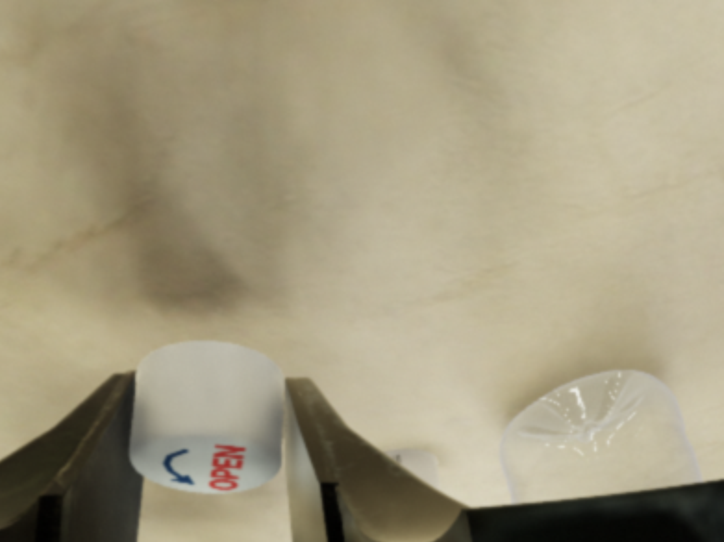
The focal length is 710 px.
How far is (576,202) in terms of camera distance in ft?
0.484

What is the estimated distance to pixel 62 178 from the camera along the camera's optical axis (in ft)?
0.408

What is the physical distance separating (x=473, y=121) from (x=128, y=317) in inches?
3.57

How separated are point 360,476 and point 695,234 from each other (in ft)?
0.374

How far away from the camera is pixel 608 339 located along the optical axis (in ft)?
0.634

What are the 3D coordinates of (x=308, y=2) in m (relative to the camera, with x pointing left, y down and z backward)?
(0.007, -0.042, -0.104)

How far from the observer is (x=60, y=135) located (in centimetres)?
11.7

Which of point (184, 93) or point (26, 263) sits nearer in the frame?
point (184, 93)

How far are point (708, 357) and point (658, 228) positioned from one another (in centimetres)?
7.8

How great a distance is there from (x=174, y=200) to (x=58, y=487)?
0.067 metres

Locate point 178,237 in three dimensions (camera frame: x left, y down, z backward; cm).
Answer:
(3.7, -0.7, -14.1)

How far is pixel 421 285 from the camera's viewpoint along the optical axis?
0.537ft

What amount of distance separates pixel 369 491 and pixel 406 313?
89mm

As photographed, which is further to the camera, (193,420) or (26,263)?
(26,263)

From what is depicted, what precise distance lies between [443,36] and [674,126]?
5.5 centimetres

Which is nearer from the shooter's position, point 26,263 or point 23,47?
point 23,47

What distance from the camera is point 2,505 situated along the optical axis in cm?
7.2

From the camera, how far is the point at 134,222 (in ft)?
0.447

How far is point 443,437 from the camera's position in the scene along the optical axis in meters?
0.229

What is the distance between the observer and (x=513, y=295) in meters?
0.171

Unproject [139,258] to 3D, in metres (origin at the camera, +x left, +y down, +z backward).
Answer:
(0.047, -0.003, -0.145)
